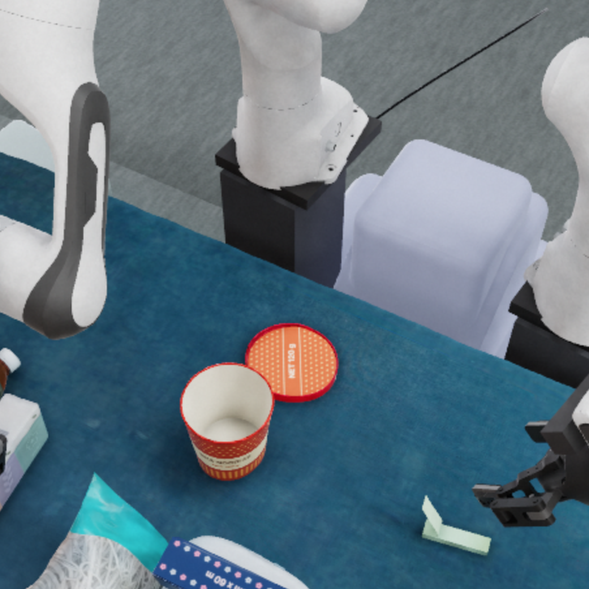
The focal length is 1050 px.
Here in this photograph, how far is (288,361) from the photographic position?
1.38m

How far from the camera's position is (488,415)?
1.34 metres

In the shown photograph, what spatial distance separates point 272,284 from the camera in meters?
1.47

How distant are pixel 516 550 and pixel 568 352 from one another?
0.31 m

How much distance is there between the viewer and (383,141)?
2759 mm

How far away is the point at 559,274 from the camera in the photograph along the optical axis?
1361mm

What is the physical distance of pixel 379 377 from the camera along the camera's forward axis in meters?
1.37

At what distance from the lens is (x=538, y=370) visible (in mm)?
1471

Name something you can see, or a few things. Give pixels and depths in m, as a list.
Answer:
- clear plastic bag (89, 572): 1.086 m
- red instant noodle bucket (227, 447): 1.193 m

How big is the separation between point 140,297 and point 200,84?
1.56m

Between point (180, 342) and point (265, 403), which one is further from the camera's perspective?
point (180, 342)

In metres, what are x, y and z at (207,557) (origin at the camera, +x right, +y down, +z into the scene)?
(-0.088, 0.266, 1.047)

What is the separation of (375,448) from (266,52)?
21.21 inches

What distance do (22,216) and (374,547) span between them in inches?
28.72

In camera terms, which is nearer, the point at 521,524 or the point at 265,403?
the point at 521,524

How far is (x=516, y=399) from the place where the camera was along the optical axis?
1.35 meters

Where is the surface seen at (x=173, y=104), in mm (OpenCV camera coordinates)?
(-328, -514, 2856)

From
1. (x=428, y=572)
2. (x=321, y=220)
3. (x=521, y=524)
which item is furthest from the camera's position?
(x=321, y=220)
